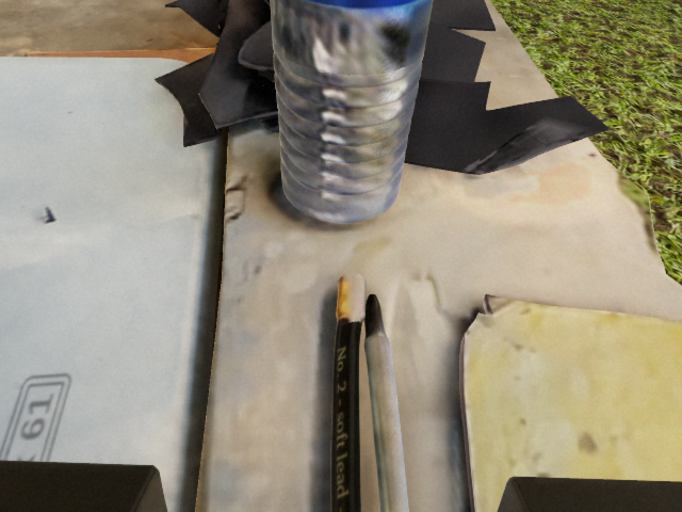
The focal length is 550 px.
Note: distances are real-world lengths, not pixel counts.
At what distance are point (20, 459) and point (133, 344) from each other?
0.180ft

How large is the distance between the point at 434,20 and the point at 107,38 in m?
1.57

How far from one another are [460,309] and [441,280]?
0.02 m

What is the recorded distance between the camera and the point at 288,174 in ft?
0.83

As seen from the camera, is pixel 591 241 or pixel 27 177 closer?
pixel 591 241

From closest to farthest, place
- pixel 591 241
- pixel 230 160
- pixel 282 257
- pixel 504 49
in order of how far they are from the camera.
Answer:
pixel 282 257 → pixel 591 241 → pixel 230 160 → pixel 504 49

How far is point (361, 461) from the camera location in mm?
183

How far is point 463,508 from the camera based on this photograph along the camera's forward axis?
0.17 metres

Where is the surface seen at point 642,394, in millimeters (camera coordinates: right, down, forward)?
(108, 50, 198)

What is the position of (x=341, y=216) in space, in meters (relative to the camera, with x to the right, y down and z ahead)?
(0.000, -0.018, 0.252)

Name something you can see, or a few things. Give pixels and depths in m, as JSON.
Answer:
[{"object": "black pencil", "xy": [345, 392], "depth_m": 0.188}, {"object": "pale grey pen", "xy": [377, 362], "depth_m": 0.198}]

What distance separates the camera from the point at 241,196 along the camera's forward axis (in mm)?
270

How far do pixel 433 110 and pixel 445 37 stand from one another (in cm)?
4.4

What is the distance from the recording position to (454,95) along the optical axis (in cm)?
32.9

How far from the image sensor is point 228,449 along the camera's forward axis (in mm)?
182

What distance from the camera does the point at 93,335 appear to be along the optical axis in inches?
8.80

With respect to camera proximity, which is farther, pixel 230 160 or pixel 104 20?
pixel 104 20

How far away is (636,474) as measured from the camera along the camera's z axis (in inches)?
6.97
